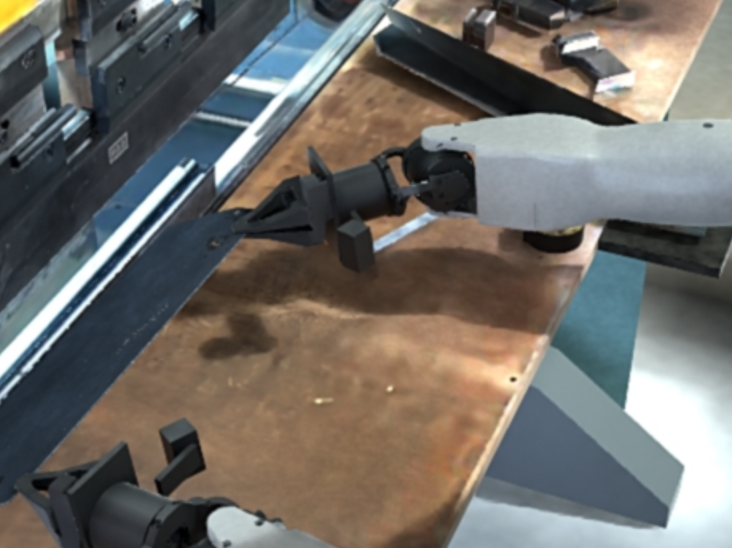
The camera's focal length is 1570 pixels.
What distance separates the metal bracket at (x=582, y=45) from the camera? 1.98 m
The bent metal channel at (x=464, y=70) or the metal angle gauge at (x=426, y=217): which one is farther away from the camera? the bent metal channel
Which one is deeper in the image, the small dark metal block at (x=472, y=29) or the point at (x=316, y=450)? the small dark metal block at (x=472, y=29)
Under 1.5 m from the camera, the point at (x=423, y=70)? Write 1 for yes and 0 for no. 0
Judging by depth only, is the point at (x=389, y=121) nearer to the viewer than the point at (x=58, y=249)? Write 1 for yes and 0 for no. 0
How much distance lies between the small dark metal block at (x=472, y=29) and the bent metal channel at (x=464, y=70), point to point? 0.07 m
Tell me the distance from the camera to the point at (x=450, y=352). 1.54 m
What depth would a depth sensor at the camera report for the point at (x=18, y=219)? 1.35 m
